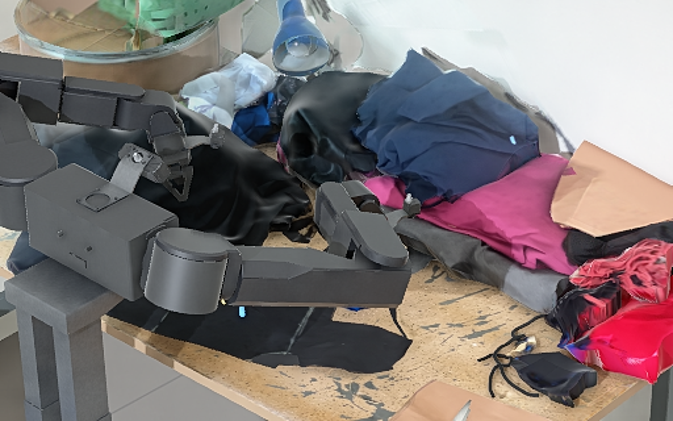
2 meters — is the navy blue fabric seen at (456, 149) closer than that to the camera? No.
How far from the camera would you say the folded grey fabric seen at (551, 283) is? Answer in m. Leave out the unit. 4.22
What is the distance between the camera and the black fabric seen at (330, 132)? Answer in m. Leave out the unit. 4.52
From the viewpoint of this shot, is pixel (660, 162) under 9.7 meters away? Yes.
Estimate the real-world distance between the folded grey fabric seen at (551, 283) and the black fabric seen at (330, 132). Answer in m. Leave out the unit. 0.59
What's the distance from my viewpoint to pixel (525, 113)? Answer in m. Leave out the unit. 4.47
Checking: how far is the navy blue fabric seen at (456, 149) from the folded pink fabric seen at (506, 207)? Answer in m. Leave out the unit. 0.16
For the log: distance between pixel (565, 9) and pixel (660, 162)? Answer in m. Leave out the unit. 0.34
